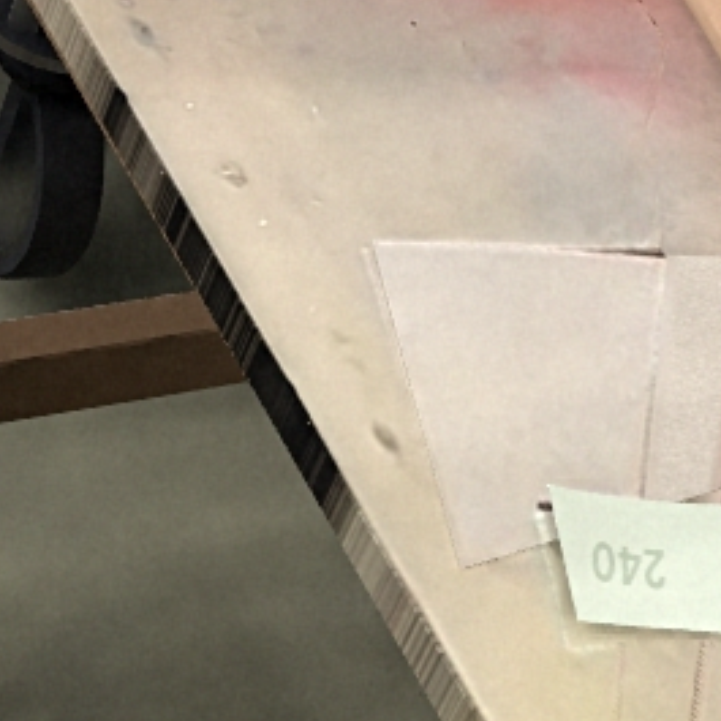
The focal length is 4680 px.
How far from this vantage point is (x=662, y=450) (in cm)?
203.0

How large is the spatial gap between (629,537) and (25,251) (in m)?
1.18

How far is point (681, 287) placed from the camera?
2.10m

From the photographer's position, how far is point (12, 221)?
3.14 metres

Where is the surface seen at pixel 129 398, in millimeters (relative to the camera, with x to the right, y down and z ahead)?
(-145, 24, 2930)

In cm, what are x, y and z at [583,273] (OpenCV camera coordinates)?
(9.9, -3.9, 209.1)

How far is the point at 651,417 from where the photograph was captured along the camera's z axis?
6.699 ft

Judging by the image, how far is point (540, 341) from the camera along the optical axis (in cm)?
205.3

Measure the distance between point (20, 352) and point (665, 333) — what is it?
2.761 feet

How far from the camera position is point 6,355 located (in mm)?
2845

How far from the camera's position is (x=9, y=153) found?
313.2 centimetres

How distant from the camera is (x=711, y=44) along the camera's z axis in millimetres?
2231

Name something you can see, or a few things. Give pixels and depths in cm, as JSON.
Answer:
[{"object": "small sandpaper strip", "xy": [659, 578], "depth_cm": 197.3}, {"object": "flat beige sandpaper sheet", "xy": [504, 355], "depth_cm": 204.0}]
